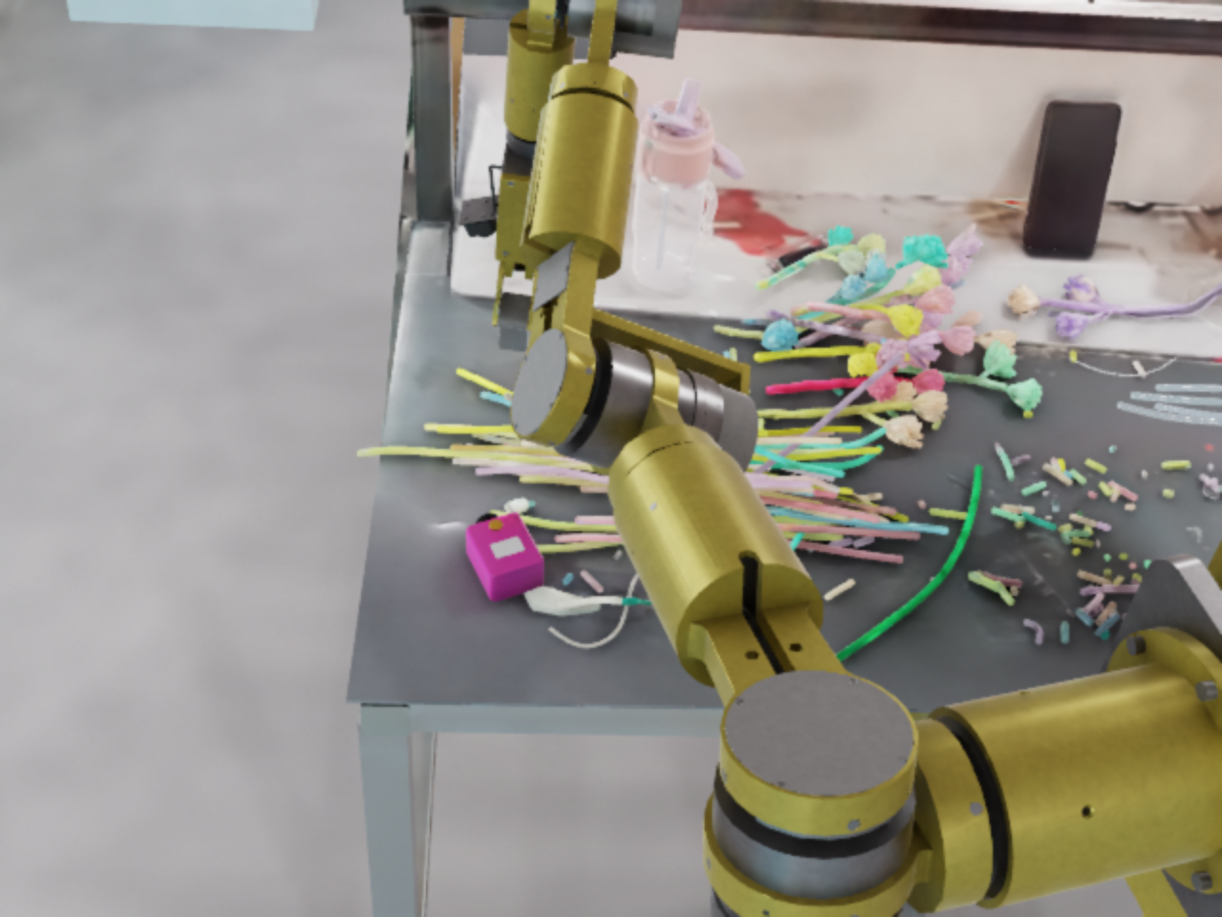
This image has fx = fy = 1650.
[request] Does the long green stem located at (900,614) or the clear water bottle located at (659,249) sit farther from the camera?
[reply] clear water bottle
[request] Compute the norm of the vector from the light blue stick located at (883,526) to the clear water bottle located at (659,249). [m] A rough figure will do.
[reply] 0.4
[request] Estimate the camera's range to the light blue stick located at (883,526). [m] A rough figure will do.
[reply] 1.5
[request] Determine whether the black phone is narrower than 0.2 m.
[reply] Yes.
